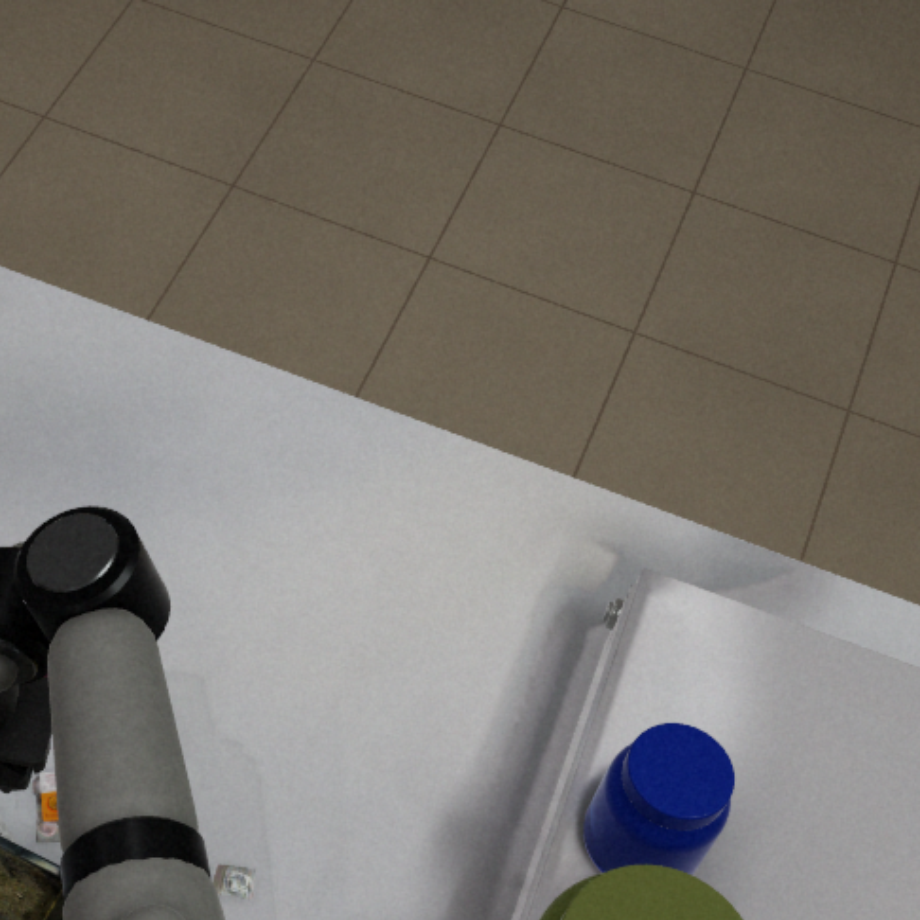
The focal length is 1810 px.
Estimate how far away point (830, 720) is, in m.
1.136
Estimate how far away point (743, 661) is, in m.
1.156
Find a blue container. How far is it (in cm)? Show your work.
Position in the image: (676, 799)
Opposite edges: (604, 777), (719, 835)
Span in pixels = √((719 − 604)² + (835 − 777)²) = 129 px
Actual span ≈ 7.0 cm
Distance = focal length × actual span ÷ span in pixels = 1810 × 7.0 ÷ 129 = 98.2 cm
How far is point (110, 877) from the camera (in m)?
0.748
